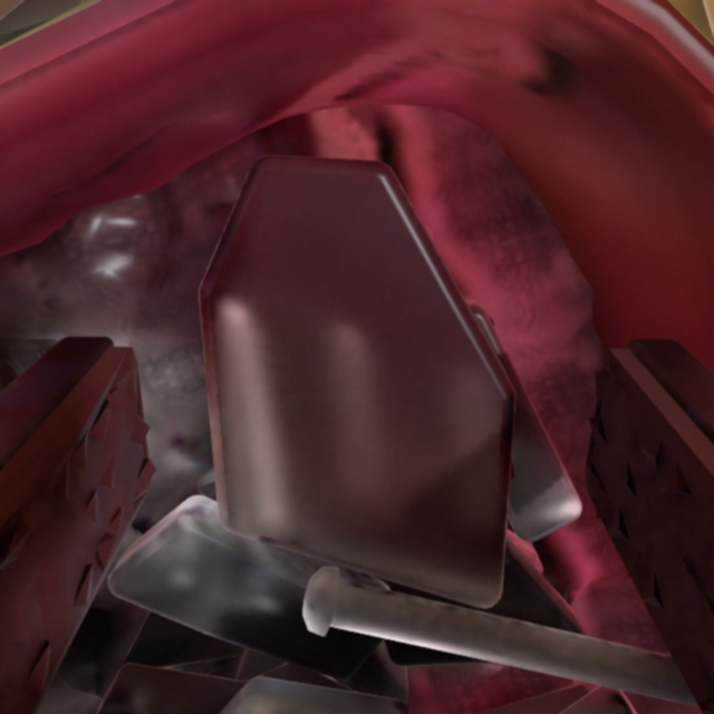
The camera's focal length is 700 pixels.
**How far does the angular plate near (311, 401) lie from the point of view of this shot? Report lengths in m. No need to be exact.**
Depth: 0.07 m.

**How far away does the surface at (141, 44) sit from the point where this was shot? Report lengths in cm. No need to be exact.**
Roughly 6 cm.

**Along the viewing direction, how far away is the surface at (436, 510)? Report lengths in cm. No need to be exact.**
That's 7 cm.

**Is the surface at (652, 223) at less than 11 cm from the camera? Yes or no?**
yes

